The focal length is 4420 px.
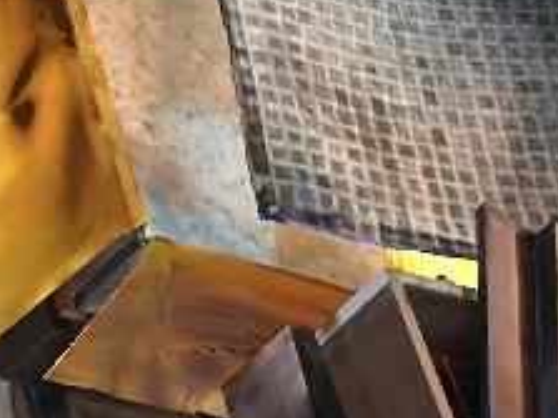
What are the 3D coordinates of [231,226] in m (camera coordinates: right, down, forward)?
(-0.048, 0.018, 4.492)

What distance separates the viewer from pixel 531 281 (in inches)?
161.11

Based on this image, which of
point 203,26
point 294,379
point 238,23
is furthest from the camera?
point 203,26

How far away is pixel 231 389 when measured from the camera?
4145mm

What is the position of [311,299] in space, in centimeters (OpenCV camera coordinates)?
(3.3, 9.2, 451.0)

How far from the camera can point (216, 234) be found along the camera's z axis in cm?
446.7

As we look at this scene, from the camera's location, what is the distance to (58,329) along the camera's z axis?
444.9 cm

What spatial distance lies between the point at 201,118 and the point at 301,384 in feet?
1.891

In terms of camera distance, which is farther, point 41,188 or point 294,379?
point 41,188

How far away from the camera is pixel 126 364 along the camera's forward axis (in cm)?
447.5

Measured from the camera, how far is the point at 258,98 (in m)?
4.331

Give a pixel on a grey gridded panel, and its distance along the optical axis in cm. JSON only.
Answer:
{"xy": [391, 23], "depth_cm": 451.6}

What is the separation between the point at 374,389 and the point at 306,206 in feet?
1.200

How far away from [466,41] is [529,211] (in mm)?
209

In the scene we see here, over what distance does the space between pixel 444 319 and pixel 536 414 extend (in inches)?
5.90

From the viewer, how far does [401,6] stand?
14.888 feet

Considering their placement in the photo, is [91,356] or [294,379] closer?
[294,379]

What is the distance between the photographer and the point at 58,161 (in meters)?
4.458
